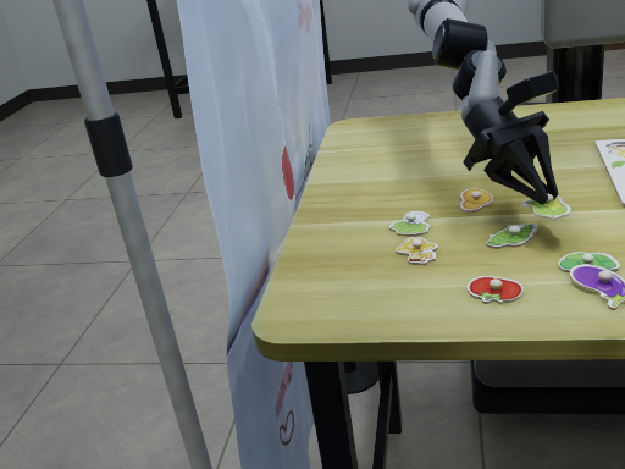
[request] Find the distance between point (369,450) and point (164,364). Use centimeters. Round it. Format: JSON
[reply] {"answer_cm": 101}
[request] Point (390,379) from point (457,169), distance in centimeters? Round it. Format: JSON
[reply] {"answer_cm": 61}
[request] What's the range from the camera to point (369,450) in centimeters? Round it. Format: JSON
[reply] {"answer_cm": 157}
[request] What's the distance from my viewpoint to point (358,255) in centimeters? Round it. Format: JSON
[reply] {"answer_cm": 87}
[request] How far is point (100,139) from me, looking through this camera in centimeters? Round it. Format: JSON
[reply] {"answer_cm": 56}
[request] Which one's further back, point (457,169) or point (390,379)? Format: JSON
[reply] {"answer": "point (390,379)"}
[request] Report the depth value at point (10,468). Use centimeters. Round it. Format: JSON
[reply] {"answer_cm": 168}
